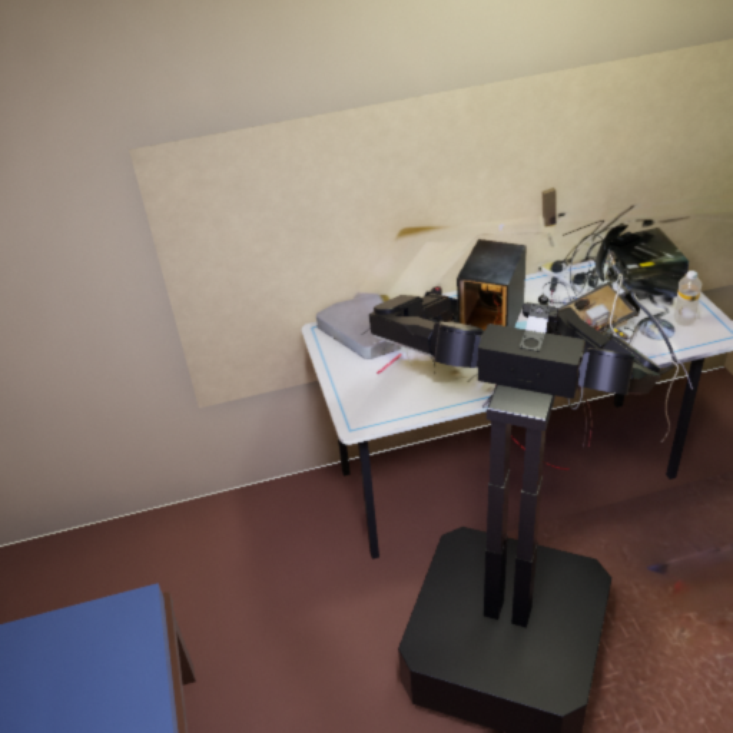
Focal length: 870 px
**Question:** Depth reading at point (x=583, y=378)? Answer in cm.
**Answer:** about 223 cm

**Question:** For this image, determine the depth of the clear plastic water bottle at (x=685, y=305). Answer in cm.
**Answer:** about 304 cm

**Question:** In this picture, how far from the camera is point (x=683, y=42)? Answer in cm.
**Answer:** about 296 cm

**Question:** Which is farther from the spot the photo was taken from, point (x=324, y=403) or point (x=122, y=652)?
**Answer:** point (x=324, y=403)

